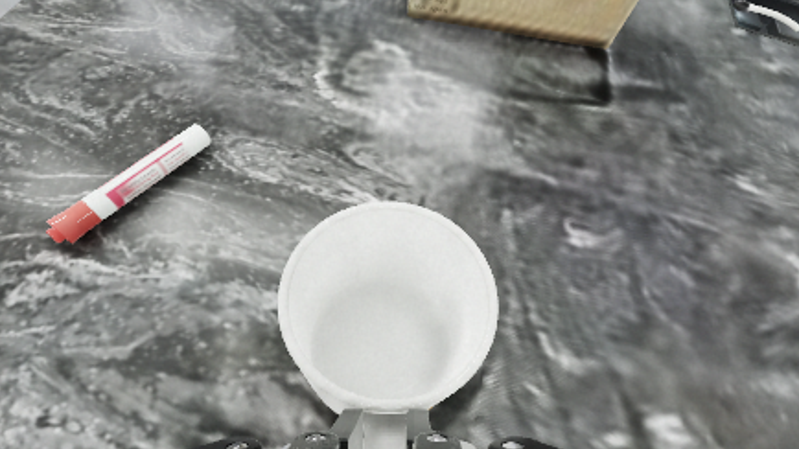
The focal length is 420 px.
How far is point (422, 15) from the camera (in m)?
0.444
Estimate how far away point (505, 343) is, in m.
0.292
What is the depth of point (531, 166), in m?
0.374
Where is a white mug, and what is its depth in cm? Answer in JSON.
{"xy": [370, 345], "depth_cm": 25.3}
